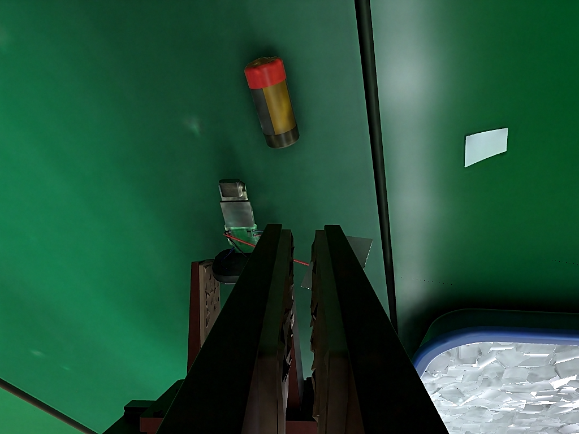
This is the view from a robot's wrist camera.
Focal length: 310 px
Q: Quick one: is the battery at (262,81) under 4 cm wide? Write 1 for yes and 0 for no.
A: 1
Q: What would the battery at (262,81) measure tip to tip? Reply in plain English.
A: around 3.7 cm
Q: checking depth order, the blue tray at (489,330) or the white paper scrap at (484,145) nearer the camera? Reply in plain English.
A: The white paper scrap is in front.
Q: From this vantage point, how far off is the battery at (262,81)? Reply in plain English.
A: 12.0 cm, roughly.
